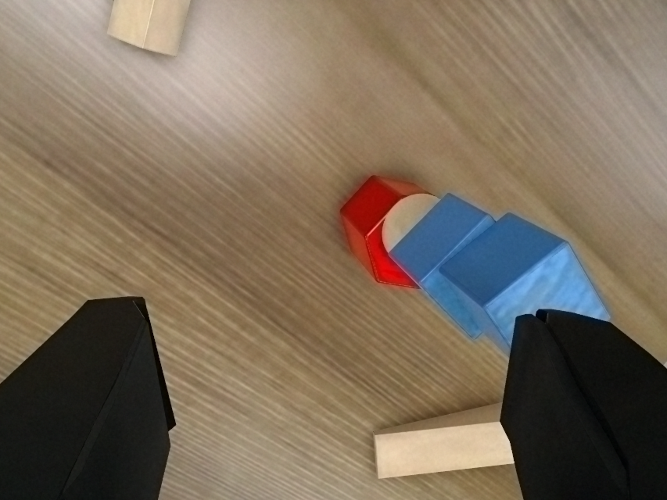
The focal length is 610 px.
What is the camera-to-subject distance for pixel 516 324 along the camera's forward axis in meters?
0.088

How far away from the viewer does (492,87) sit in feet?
0.899

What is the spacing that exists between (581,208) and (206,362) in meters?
0.200

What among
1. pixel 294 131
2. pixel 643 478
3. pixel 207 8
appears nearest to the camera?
pixel 643 478

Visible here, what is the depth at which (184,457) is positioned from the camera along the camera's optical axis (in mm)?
296

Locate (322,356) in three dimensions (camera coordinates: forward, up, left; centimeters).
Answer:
(29.7, -5.2, 0.5)

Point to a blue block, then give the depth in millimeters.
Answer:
[468,223], 184 millimeters

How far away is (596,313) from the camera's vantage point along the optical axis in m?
0.164

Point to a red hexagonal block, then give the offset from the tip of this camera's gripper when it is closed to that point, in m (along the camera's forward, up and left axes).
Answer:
(365,211), offset (0.157, 0.032, -0.012)

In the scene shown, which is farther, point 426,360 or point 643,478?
point 426,360

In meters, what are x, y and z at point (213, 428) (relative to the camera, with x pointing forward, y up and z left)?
(0.295, -0.087, 0.058)

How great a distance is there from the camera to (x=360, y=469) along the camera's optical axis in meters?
0.326

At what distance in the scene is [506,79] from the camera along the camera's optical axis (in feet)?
0.900

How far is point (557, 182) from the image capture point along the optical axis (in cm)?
29.9

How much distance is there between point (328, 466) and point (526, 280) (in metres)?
0.204

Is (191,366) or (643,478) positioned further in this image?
(191,366)

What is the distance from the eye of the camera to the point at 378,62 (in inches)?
10.14

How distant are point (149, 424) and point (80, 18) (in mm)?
192

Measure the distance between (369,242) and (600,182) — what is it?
0.140 metres
